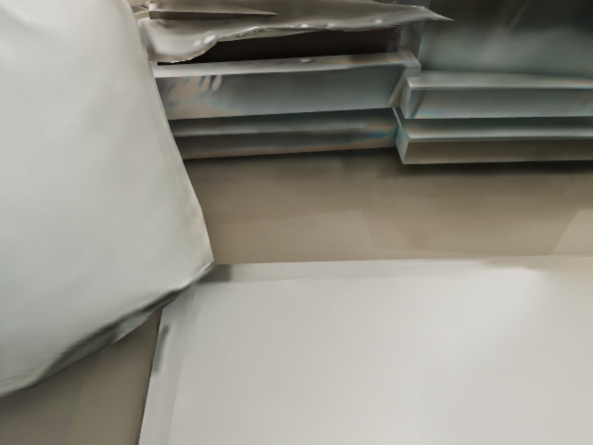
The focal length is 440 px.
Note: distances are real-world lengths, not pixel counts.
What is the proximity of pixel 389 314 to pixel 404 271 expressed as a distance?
21mm

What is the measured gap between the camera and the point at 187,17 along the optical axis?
0.18 m

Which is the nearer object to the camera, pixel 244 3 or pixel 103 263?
pixel 103 263

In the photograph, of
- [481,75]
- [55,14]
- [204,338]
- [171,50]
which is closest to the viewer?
[55,14]

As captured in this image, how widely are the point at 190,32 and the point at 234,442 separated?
0.507 ft

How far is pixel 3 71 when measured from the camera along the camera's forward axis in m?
0.10

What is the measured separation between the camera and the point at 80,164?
0.12 m

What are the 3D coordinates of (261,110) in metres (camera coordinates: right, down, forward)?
(-0.016, -0.051, 0.204)

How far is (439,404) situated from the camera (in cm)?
12.4

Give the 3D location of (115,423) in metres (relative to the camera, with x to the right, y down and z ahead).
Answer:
(-0.049, 0.054, 0.120)

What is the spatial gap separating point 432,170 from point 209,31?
11.9 cm

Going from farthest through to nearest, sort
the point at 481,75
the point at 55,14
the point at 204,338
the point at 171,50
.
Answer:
the point at 481,75 → the point at 171,50 → the point at 204,338 → the point at 55,14

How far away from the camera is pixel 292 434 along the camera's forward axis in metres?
0.12

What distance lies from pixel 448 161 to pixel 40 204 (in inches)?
6.70

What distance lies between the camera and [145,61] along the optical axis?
168 millimetres

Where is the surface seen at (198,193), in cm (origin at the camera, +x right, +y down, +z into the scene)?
(-4.3, -1.3, 19.3)

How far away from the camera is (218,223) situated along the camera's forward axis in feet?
0.59

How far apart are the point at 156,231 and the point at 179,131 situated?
77mm

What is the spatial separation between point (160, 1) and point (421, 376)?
0.582 ft

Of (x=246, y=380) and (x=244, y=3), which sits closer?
(x=246, y=380)

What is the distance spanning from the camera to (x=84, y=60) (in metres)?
0.12

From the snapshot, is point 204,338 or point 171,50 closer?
point 204,338

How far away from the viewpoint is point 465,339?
0.458 feet
